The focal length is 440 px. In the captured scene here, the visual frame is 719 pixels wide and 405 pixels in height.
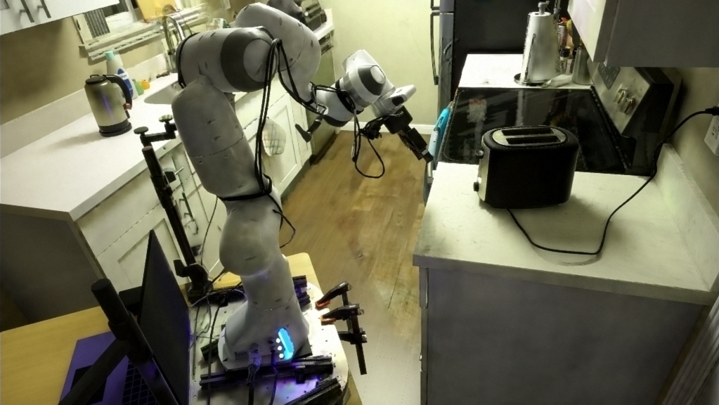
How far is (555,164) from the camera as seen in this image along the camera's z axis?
112.8 centimetres

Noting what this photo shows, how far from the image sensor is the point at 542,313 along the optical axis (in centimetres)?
112.4

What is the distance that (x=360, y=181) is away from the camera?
3.198 m

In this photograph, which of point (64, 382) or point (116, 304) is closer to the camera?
point (116, 304)

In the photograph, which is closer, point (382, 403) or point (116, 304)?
point (116, 304)

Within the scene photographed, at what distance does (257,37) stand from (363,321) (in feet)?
5.356

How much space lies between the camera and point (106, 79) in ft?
6.017

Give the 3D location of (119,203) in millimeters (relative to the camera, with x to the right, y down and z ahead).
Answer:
(-892, 4, 1623)

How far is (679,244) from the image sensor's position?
1056 mm

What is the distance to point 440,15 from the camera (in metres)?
2.508

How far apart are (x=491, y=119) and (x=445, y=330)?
2.928 feet

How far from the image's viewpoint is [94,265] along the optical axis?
157.0cm

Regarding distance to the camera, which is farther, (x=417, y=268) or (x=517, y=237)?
(x=417, y=268)

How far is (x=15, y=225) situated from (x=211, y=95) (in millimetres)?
1314

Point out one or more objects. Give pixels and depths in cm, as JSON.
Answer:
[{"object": "cabinet door", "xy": [585, 18], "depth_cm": 86.6}, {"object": "black toaster", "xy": [533, 153], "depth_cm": 111.3}, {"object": "paper towel roll", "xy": [547, 53], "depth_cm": 194.7}, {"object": "kettle", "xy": [112, 126], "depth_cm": 187.0}]

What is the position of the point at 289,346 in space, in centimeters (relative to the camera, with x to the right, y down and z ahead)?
(-16.1, 33.4, 101.1)

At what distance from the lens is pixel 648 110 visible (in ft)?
4.008

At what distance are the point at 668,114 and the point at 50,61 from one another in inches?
95.71
